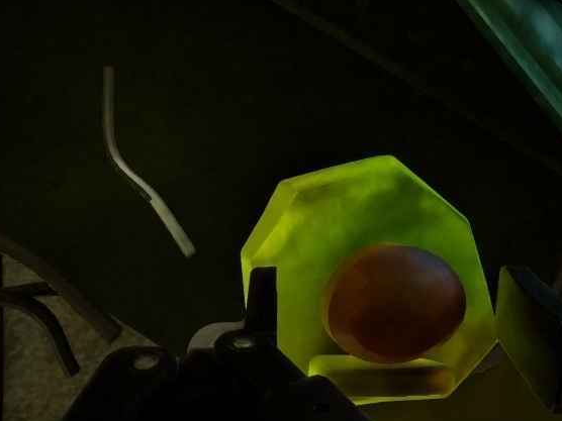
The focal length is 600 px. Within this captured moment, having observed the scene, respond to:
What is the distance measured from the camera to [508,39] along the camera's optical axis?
0.771 feet

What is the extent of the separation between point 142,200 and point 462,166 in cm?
13.6

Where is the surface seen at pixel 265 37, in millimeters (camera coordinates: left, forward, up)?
(7, 253, 74)

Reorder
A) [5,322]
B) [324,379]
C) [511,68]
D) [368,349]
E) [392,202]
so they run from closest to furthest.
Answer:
[324,379]
[368,349]
[392,202]
[511,68]
[5,322]

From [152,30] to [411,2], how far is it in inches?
4.31

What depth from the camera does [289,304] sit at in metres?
0.184

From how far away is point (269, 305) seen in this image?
138 millimetres

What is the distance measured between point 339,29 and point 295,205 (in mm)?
92

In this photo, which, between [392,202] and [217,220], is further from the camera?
[217,220]

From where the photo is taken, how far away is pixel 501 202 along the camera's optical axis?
254 mm

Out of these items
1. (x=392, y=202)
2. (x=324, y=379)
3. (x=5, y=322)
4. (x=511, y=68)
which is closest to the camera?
(x=324, y=379)

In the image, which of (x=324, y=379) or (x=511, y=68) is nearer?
(x=324, y=379)

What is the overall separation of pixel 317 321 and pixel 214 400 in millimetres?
76

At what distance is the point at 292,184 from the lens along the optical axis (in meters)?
0.196

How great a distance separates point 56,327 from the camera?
21.8cm

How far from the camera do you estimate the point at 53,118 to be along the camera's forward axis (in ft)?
0.816

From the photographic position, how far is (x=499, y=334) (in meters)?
0.163

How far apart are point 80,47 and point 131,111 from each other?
0.113 feet

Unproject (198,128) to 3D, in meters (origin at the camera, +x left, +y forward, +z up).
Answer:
(0.034, 0.251, 0.034)

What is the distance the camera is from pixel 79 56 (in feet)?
0.821

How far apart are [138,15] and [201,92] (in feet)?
0.138

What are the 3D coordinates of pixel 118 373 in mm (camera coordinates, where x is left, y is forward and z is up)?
(29, 108, -29)

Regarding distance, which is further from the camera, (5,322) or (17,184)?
(5,322)
